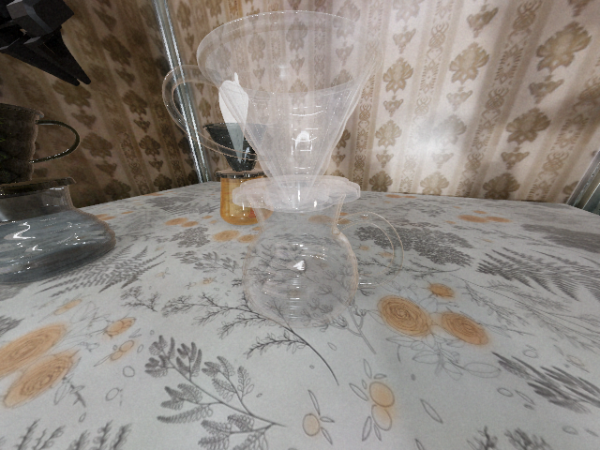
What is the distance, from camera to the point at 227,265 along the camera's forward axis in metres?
0.213

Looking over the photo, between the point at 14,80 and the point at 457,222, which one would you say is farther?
the point at 14,80

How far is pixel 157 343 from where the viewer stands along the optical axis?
5.09 inches

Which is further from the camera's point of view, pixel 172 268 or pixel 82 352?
pixel 172 268

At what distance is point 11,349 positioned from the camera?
0.129m

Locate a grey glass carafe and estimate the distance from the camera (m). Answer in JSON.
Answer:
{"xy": [45, 247], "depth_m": 0.188}

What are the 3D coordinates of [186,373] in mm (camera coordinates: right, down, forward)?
(-73, 96, 111)

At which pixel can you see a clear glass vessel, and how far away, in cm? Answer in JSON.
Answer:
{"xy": [296, 260], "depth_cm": 12.1}

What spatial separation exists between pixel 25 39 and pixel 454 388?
70.6cm

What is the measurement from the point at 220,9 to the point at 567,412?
3.245ft

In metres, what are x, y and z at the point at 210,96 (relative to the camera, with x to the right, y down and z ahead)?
(-0.354, -0.509, 0.684)

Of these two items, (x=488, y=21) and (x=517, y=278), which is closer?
(x=517, y=278)

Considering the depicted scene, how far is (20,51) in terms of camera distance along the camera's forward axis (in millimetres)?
285

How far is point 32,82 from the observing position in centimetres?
41.9

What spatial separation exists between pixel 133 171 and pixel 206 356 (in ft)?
2.524

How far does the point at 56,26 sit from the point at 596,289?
726 mm

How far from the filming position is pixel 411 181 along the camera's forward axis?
1.700 ft

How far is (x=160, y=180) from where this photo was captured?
0.689 metres

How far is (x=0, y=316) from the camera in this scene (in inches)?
6.13
